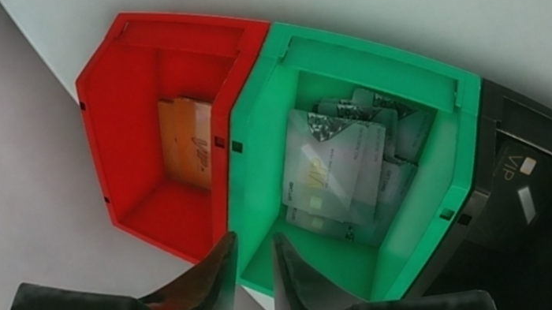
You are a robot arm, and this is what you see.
remaining end effector advance to the red bin located at <126, 108> = 4.9 inches
sideways move to the point at <549, 44> = right: 6.9 inches
sideways offset of the red bin located at <126, 108> from fingertips = left: 4.0 inches
the silver credit card located at <318, 158> distance along gripper axis = 3.3 inches
